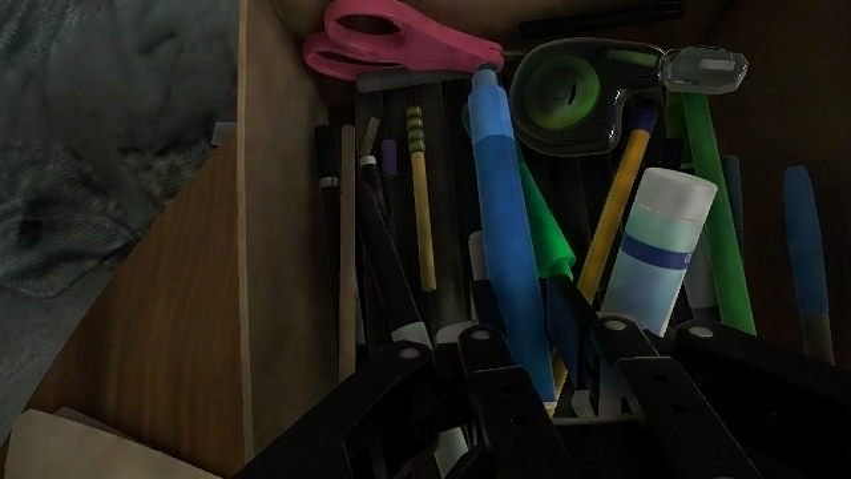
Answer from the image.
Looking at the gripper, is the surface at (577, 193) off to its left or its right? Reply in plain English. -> To line up with the surface at (577, 193), the gripper must shift right.
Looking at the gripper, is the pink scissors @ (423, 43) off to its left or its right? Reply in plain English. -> To line up with the pink scissors @ (423, 43), the gripper must shift left.
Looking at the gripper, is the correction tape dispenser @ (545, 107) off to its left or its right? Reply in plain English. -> To line up with the correction tape dispenser @ (545, 107), the gripper must shift right.
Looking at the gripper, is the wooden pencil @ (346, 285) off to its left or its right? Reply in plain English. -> To line up with the wooden pencil @ (346, 285), the gripper must shift left.
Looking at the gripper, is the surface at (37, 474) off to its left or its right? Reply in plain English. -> To line up with the surface at (37, 474), the gripper must shift left.
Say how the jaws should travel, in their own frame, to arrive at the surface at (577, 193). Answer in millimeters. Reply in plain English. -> In the gripper's own frame, the offset from the fingertips to the surface at (577, 193) is 35 mm to the right, 26 mm up and 57 mm forward.
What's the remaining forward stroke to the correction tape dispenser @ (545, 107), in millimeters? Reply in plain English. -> Looking down the gripper's axis, the fingertips are behind the correction tape dispenser @ (545, 107) by 52 mm.
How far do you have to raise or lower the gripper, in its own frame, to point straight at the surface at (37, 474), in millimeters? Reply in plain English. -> The TCP, moving up or down in the gripper frame to center on the surface at (37, 474), needs to go 95 mm down.
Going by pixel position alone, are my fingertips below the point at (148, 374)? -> No.
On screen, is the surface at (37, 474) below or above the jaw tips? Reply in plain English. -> The surface at (37, 474) appears below the jaw tips in the 2D image.
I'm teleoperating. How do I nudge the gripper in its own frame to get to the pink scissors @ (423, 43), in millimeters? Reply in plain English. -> The fingertips will meet the pink scissors @ (423, 43) after a gripper-frame move of 33 mm to the left, 88 mm up and 58 mm forward.
